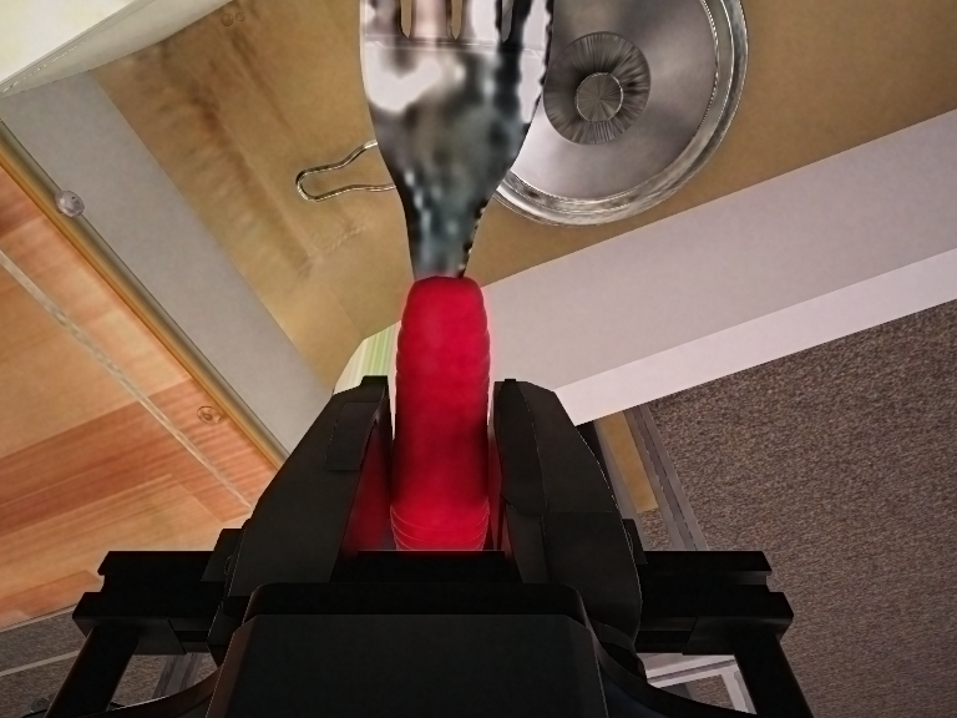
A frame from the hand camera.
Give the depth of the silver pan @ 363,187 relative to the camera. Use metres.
approximately 0.224 m
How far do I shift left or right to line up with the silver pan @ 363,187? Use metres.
left: 0.033 m
